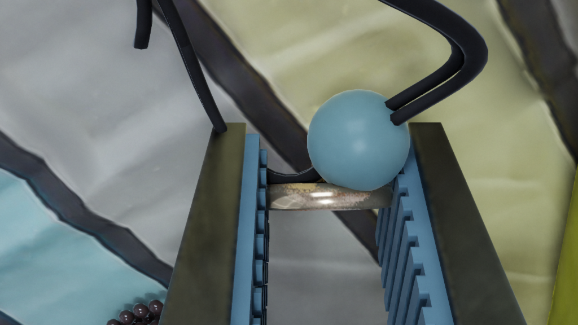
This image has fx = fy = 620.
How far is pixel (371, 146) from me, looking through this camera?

Roughly 7.8 cm.

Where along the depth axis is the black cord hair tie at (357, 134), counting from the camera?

Roughly 7.8 cm.

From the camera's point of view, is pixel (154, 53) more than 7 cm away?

Yes.

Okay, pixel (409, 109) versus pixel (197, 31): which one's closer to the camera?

Pixel (409, 109).

